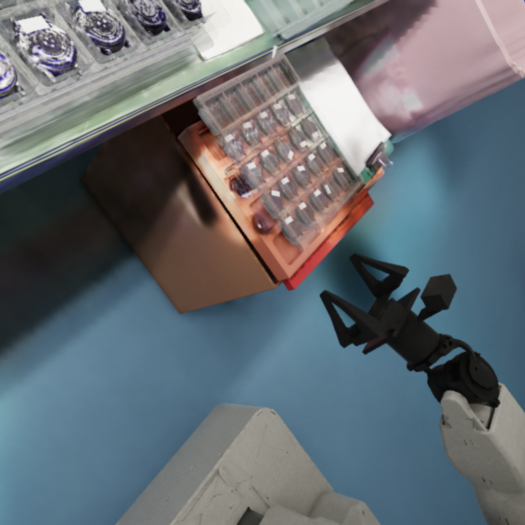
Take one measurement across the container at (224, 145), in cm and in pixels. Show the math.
Physical size ≈ 33.5 cm
Edge pixels: (193, 100), (300, 252)
Size in pixels = √((300 − 193)² + (252 − 100)²) = 186 px
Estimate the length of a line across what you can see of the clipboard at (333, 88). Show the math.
Physical size ≈ 33.2 cm
Edge pixels: (307, 44), (381, 166)
Size in pixels = √((381 − 307)² + (166 − 44)²) = 143 px
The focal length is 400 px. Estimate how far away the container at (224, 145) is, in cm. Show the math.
Depth = focal length × physical size / size in pixels = 400 × 33.5 / 186 = 72.0 cm
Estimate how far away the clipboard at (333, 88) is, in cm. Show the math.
Depth = focal length × physical size / size in pixels = 400 × 33.2 / 143 = 92.9 cm
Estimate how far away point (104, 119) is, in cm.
37.7
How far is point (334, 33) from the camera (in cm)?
169.7
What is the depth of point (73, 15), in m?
0.330
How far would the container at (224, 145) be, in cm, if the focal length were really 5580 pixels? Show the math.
Depth = focal length × physical size / size in pixels = 5580 × 33.5 / 186 = 1005.0 cm
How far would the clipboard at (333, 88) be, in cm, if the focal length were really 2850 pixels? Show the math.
Depth = focal length × physical size / size in pixels = 2850 × 33.2 / 143 = 661.7 cm
